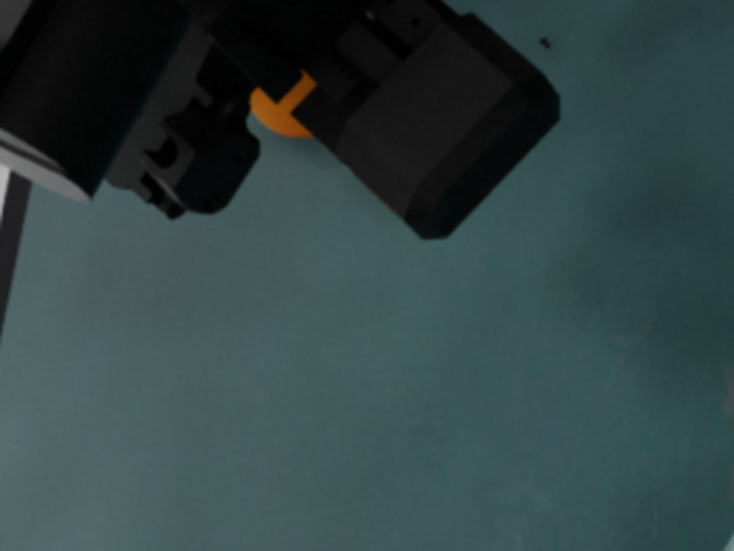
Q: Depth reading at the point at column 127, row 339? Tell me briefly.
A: 1079 millimetres from the camera.
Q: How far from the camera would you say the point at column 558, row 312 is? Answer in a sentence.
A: Its depth is about 1024 millimetres.
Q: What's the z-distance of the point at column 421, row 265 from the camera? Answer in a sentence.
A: It's roughly 1049 millimetres from the lens.
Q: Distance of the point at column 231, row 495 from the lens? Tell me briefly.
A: 1040 millimetres or so.
